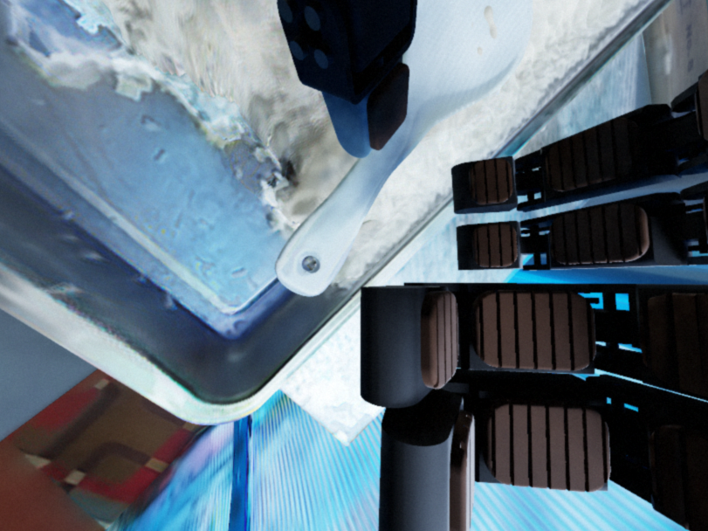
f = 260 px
I want the depth gap: how far behind the spot at pixel (x=655, y=391) is the spot at pixel (x=180, y=144) in millimetres?
110mm
Distance of the spot at pixel (x=655, y=391) relative to the spot at pixel (x=360, y=286) in millimetres?
138mm
Need depth of the spot at pixel (x=360, y=286) from the camera. I need it in millimetres.
179mm
